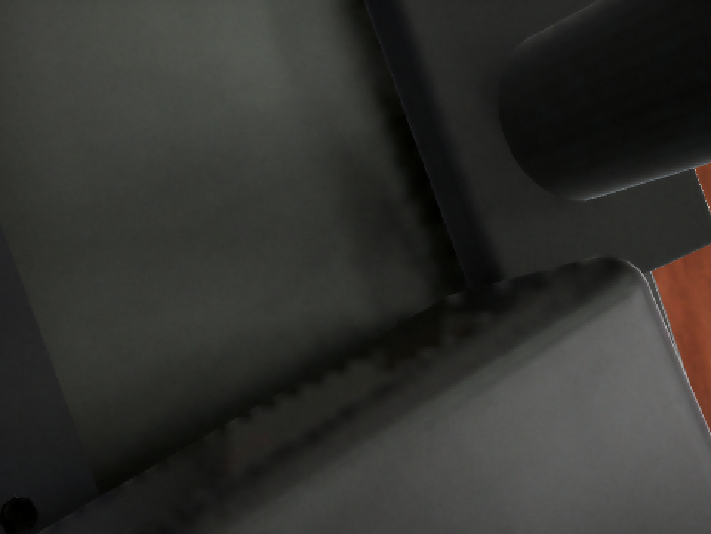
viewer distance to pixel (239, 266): 20.5cm.
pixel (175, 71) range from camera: 20.5cm.
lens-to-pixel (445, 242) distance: 22.8cm.
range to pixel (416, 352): 17.0cm.
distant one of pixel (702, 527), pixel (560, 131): Pixel (560, 131).
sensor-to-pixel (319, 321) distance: 21.2cm.
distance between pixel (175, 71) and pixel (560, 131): 7.1cm.
